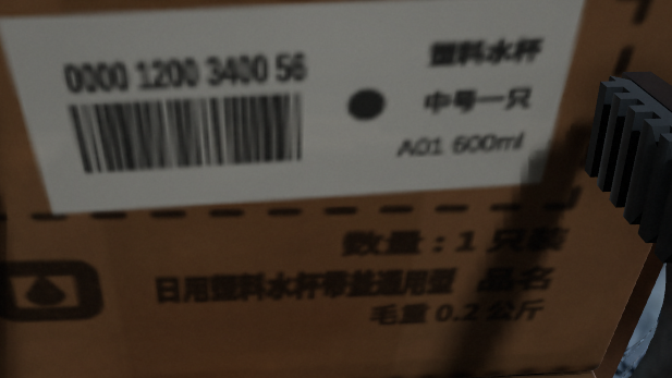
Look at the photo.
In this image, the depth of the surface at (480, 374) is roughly 0.147 m.
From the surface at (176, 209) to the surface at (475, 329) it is 0.058 m.
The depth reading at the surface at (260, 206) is 0.114 m.
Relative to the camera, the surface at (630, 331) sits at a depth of 0.403 m.
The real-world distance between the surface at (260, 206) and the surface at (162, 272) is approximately 0.020 m.
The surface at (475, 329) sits 0.138 m from the camera.
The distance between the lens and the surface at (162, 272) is 0.120 m.
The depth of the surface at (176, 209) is 0.113 m.
